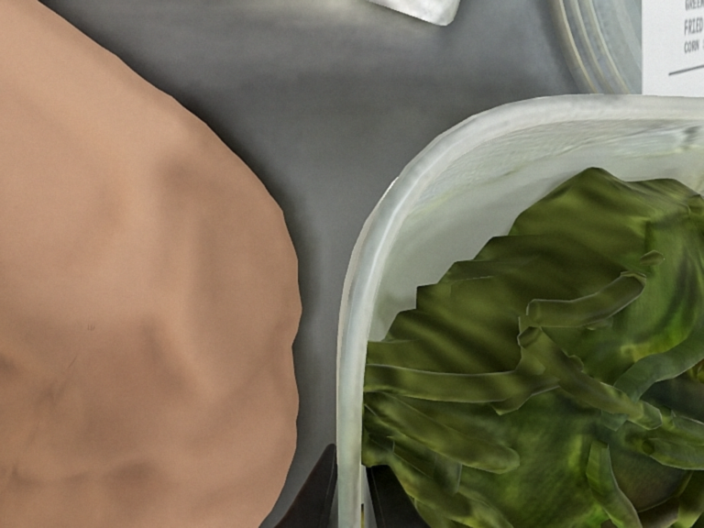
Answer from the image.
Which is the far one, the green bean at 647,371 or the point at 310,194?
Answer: point at 310,194
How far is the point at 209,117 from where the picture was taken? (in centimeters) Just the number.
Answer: 11
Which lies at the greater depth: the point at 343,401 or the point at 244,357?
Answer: point at 244,357
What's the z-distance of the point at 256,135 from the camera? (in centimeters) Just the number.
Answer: 12
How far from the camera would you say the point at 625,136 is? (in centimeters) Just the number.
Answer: 11
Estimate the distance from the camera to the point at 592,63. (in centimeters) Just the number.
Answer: 14
